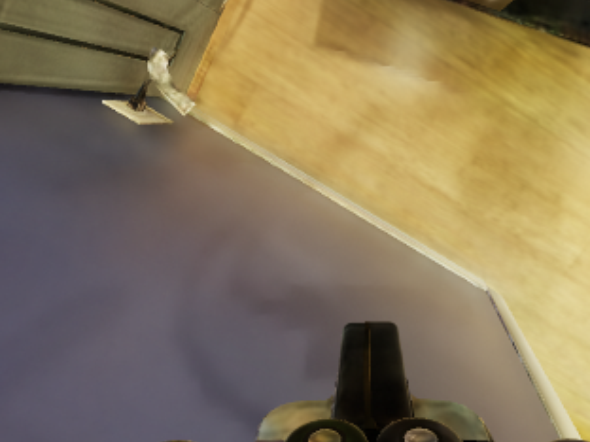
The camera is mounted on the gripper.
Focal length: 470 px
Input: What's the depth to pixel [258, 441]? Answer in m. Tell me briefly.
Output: 0.069 m or so.
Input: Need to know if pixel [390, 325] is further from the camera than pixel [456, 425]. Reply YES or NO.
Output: YES
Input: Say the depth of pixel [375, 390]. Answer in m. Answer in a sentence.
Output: Pixel [375, 390] sits about 0.073 m away.
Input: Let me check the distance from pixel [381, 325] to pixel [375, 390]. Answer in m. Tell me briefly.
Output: Around 0.024 m, point to point.
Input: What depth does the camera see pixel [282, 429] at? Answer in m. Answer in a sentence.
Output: It's roughly 0.071 m from the lens.
